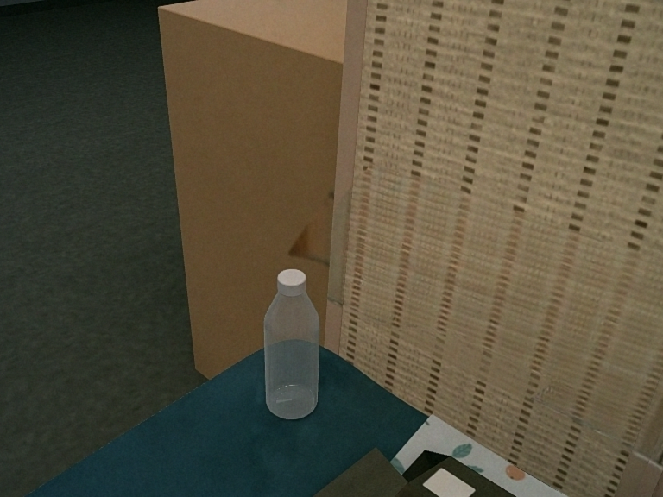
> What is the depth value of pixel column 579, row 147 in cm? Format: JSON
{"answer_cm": 69.4}
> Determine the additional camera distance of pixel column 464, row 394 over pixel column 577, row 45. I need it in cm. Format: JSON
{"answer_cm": 28.9}
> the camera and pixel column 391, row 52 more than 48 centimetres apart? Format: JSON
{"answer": true}
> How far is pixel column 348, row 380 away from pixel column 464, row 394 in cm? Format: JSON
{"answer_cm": 23.8}
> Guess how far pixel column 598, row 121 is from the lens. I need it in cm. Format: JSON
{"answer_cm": 67.1}
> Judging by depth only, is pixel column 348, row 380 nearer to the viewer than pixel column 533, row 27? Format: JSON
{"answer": false}
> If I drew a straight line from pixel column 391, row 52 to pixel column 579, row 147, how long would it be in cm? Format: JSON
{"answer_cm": 24.8}
